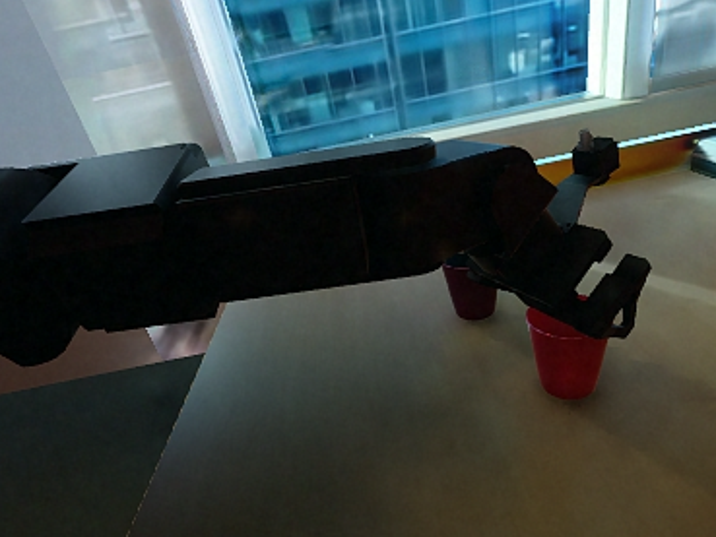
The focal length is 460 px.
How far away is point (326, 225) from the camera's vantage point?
27.2 cm

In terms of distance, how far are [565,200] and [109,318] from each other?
331 mm

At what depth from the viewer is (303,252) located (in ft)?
0.915

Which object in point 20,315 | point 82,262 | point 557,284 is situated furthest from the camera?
point 557,284

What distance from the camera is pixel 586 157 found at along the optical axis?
0.355 meters

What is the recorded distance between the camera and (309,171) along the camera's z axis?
0.267 meters

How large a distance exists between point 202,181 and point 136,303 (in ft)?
0.275

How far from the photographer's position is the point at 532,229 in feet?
1.029

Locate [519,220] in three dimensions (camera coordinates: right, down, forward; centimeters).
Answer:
(10.3, -3.1, 29.3)

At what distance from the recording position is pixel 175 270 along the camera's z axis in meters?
0.270

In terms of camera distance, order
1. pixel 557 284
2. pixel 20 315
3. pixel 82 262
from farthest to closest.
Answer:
pixel 557 284 > pixel 20 315 > pixel 82 262

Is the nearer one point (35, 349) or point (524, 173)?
point (524, 173)

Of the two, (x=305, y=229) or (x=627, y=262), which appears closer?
(x=305, y=229)

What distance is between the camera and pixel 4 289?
27.7 cm

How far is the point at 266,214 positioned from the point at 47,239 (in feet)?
0.389

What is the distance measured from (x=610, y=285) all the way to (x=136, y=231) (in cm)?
30.6

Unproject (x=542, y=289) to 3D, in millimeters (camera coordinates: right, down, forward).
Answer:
(135, 16, 331)

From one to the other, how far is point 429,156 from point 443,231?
0.145 ft

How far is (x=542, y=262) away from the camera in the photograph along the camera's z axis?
331 mm

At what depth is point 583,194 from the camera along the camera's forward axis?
1.141 ft

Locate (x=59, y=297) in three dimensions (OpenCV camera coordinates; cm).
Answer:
(-17.3, 1.8, 28.2)

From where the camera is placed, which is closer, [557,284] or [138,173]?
[138,173]

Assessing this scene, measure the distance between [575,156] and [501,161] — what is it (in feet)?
0.390
